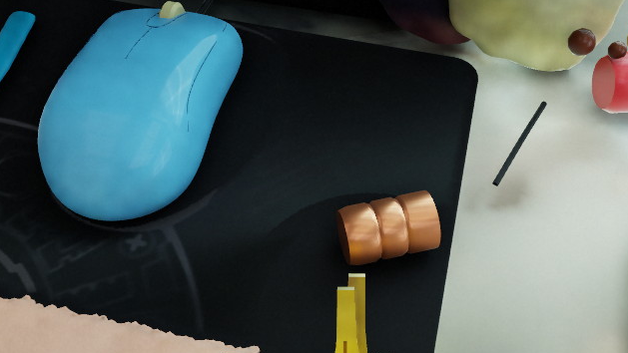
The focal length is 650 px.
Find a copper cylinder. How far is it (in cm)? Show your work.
Pixel: (399, 234)
Endpoints: (339, 238), (438, 218)
Apparent size = sqrt((438 - 339)^2 + (238 - 218)^2) = 101 px
Real size: about 3.7 cm
Distance from the camera = focal length * real size / apparent size = 650 * 3.7 / 101 = 23.8 cm
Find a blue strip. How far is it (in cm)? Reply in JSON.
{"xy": [15, 32], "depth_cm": 30.4}
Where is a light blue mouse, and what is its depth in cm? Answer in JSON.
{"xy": [165, 59], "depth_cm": 25.3}
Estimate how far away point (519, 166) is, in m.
0.28
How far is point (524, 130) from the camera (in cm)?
28.6
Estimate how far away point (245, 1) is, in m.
0.34
